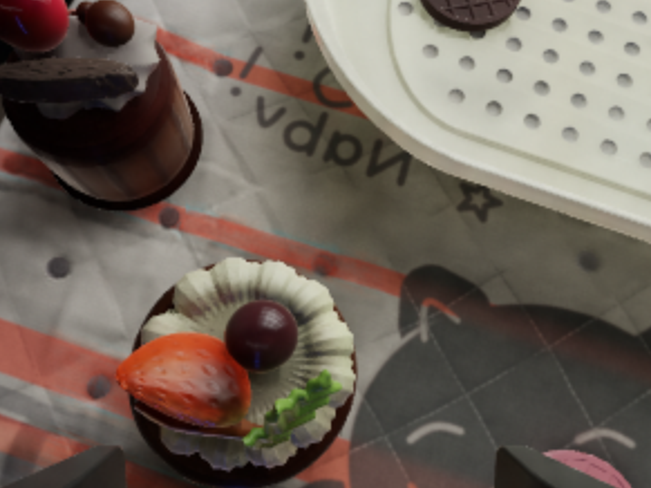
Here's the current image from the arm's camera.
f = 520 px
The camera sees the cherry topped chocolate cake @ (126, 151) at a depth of 168 millimeters.
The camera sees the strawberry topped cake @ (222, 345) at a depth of 130 millimeters.
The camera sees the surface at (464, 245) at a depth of 205 millimeters.
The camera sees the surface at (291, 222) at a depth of 204 millimeters.
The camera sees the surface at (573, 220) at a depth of 210 millimeters.
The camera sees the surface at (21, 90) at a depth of 146 millimeters.
